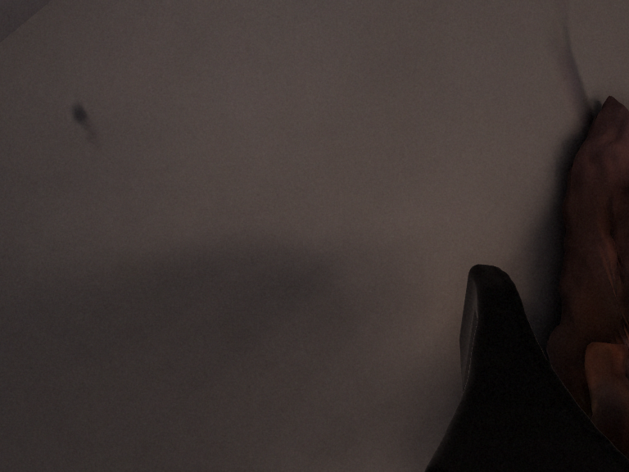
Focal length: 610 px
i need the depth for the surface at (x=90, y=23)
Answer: 17.7 cm.
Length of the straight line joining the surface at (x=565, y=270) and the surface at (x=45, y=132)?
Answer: 15.6 cm.
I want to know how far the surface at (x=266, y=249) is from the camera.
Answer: 17.6 cm.
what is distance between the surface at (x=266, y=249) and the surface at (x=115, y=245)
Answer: 4.2 cm.
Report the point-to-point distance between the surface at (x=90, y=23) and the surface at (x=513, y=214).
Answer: 13.6 cm.
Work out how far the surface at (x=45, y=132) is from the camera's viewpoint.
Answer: 17.4 cm.
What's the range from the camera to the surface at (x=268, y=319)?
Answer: 17.4 cm.
